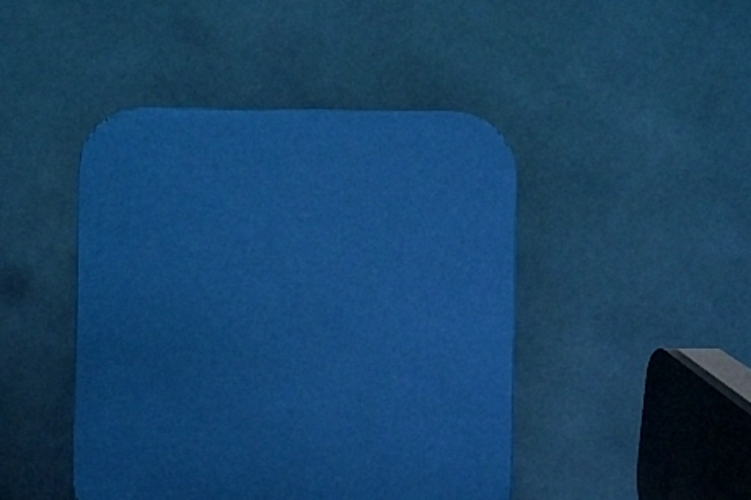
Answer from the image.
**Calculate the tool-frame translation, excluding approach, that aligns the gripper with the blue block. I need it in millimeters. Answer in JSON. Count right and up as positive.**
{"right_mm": 4, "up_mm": 2}

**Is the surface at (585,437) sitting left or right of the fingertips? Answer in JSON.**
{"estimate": "right"}

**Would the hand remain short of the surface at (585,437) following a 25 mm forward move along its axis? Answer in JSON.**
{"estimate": true}

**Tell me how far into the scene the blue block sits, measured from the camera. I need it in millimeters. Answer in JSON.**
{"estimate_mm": 117}

